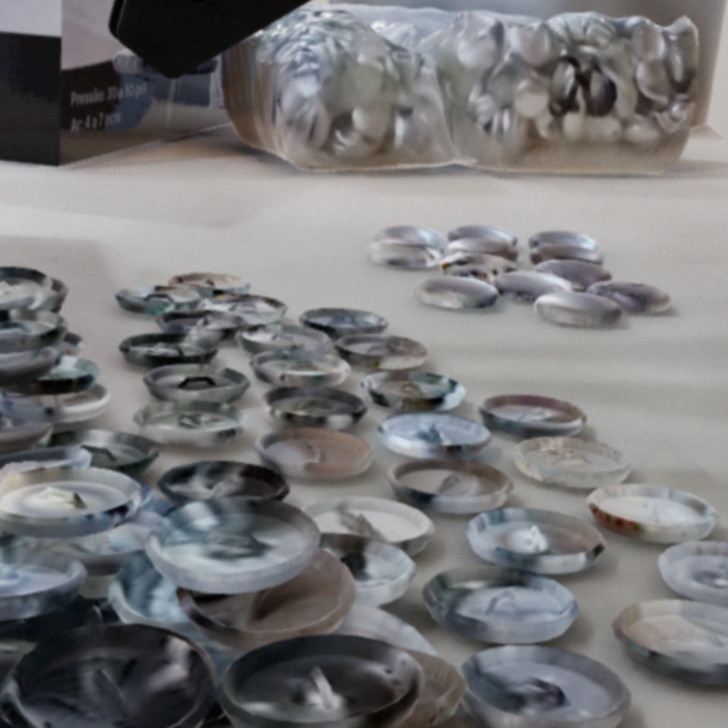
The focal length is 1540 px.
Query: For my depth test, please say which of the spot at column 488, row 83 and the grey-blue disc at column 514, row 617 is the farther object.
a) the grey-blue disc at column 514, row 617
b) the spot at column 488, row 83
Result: b) the spot at column 488, row 83
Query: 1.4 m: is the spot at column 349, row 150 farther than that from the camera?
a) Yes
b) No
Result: b) No
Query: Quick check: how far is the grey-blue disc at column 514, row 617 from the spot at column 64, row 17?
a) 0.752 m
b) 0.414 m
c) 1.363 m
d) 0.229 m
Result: b) 0.414 m
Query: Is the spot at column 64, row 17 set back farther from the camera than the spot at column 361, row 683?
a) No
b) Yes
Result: b) Yes
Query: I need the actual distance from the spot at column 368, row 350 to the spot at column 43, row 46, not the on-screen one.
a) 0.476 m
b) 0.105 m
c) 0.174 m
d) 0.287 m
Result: d) 0.287 m
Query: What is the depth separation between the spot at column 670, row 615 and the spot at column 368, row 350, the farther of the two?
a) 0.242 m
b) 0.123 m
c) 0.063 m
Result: b) 0.123 m
